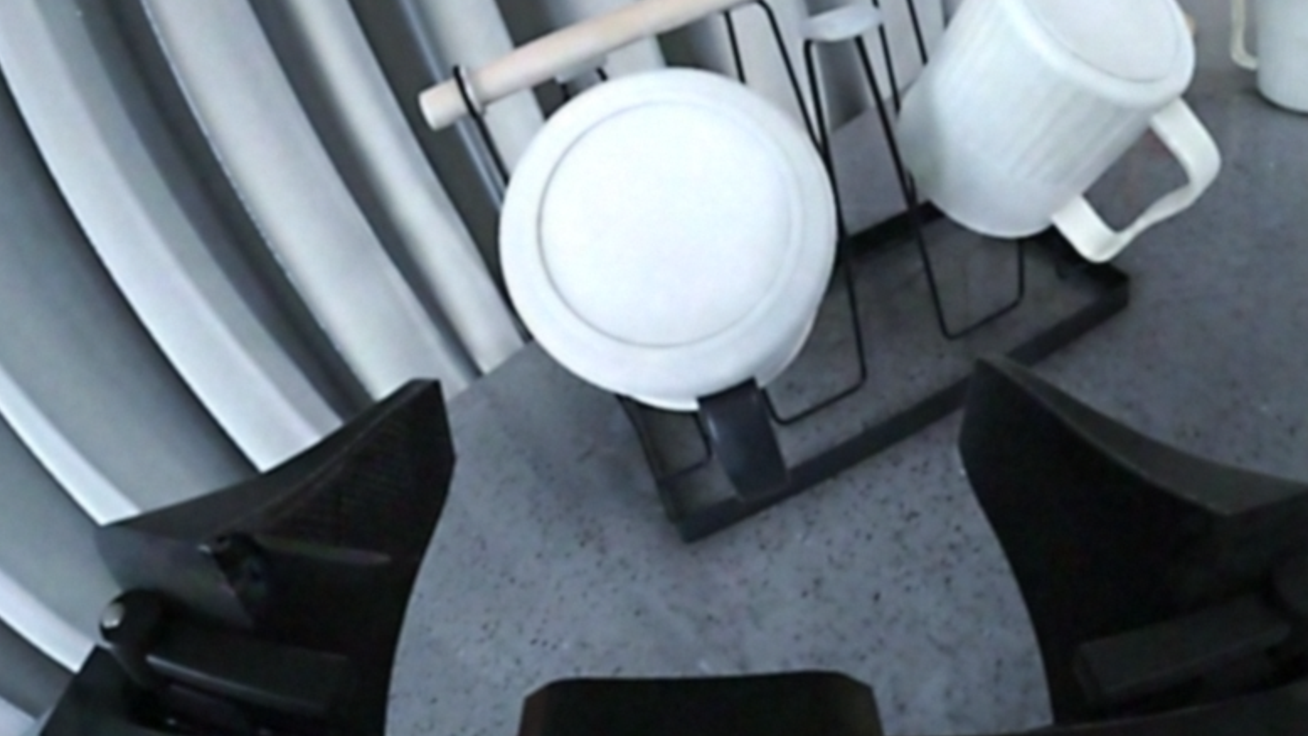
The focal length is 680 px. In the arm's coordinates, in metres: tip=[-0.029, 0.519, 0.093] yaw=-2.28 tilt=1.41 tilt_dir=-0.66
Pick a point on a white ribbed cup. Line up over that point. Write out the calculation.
White ribbed cup: at (1101, 31)
Spot straight below the gripper: (830, 682)
Offset right in the image ≈ 0.129 m
Offset up in the image ≈ 0.092 m
Image right, in the arm's axes = (cos(yaw), sin(yaw)) = (cos(-2.28), sin(-2.28)) = (-0.651, -0.759)
Image up, in the arm's axes = (-sin(yaw), cos(yaw)) = (0.759, -0.651)
Move = offset right × image right + offset up × image up = 0.129 × (-0.651, -0.759) + 0.092 × (0.759, -0.651) = (-0.014, -0.158) m
Goal = tip + move = (-0.029, 0.519) + (-0.014, -0.158) = (-0.043, 0.361) m
Length of the move = √((-0.014)² + (-0.158)²) = 0.159 m
Lined up before the move (within 0.02 m)? 0.159 ≥ 0.02, so no
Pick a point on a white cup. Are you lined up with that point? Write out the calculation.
White cup: at (664, 270)
Spot straight below the gripper: (830, 682)
Offset right in the image ≈ -0.009 m
Offset up in the image ≈ 0.055 m
Image right, in the arm's axes = (cos(yaw), sin(yaw)) = (cos(-2.28), sin(-2.28)) = (-0.651, -0.759)
Image up, in the arm's axes = (-sin(yaw), cos(yaw)) = (0.759, -0.651)
Move = offset right × image right + offset up × image up = -0.009 × (-0.651, -0.759) + 0.055 × (0.759, -0.651) = (0.048, -0.029) m
Goal = tip + move = (-0.029, 0.519) + (0.048, -0.029) = (0.019, 0.490) m
Length of the move = √(0.048² + (-0.029)²) = 0.056 m
Lined up (within 0.02 m)? 0.056 ≥ 0.02, so no
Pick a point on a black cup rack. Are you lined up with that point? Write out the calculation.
Black cup rack: at (674, 10)
Spot straight below the gripper: (830, 682)
Offset right in the image ≈ 0.006 m (measured in the arm's xy plane; from this camera angle, the point appears left of the landing spot)
Offset up in the image ≈ 0.142 m
Image right, in the arm's axes = (cos(yaw), sin(yaw)) = (cos(-2.28), sin(-2.28)) = (-0.651, -0.759)
Image up, in the arm's axes = (-sin(yaw), cos(yaw)) = (0.759, -0.651)
Move = offset right × image right + offset up × image up = 0.006 × (-0.651, -0.759) + 0.142 × (0.759, -0.651) = (0.104, -0.097) m
Goal = tip + move = (-0.029, 0.519) + (0.104, -0.097) = (0.075, 0.422) m
Length of the move = √(0.104² + (-0.097)²) = 0.142 m
Lined up (within 0.02 m)? 0.142 ≥ 0.02, so no
